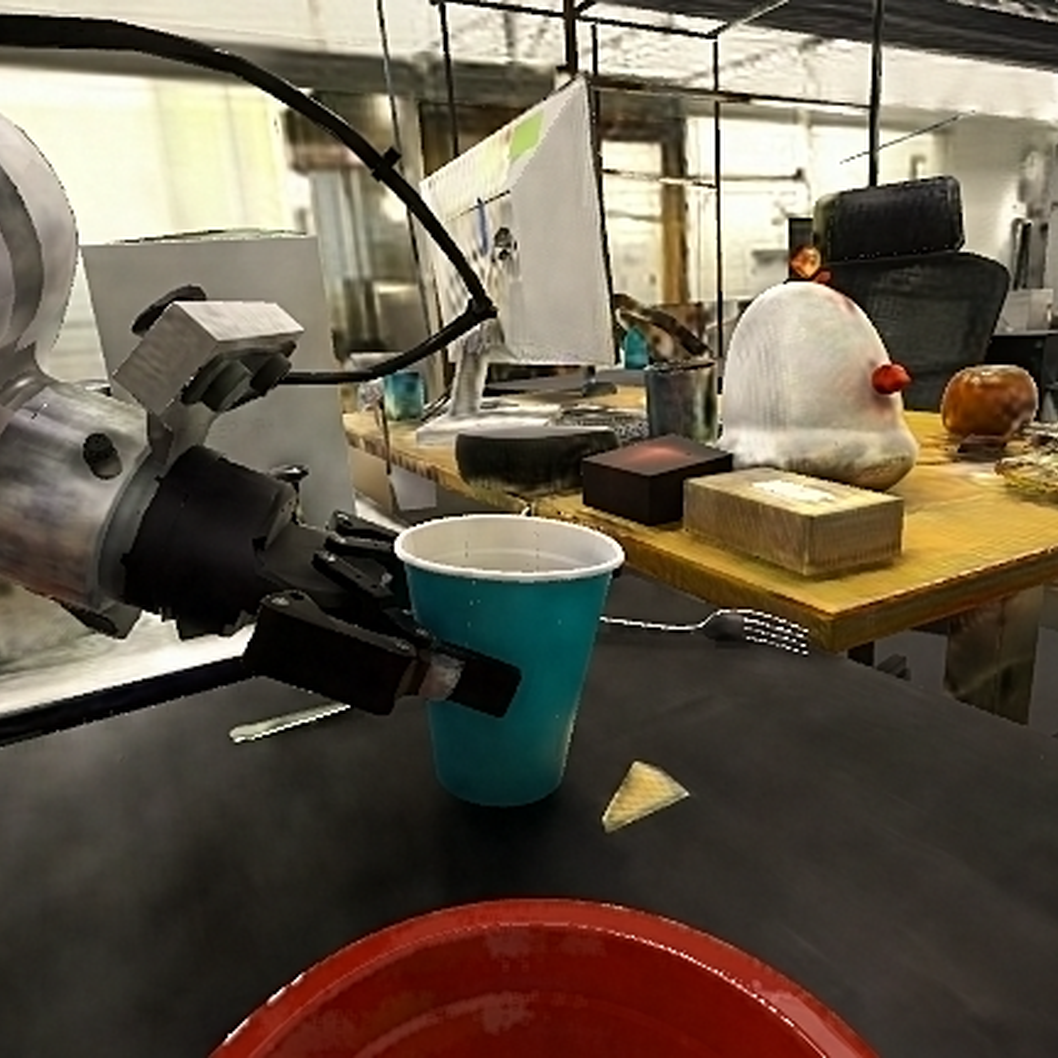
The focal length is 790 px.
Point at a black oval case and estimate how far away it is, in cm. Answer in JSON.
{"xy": [540, 449], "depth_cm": 86.9}
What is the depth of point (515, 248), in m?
1.225
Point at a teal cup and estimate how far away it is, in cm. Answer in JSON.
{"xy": [562, 584], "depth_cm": 31.9}
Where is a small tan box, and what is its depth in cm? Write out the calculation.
Location: (767, 527)
Edge pixels: (683, 498), (900, 546)
Span in pixels = √((900 - 683)² + (546 - 498)²) = 222 px
Actual span ≈ 17.9 cm
Depth = focal length · actual span / span in pixels = 790 · 17.9 / 222 = 63.7 cm
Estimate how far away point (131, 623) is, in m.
0.387
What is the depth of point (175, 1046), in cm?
25.5
